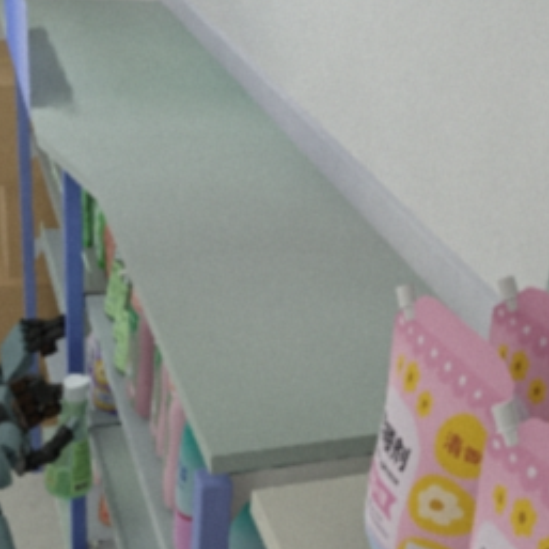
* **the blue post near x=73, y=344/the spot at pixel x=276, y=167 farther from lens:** The blue post near x=73, y=344
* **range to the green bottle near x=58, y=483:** 6.1 ft
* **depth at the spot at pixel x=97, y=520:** 7.6 ft
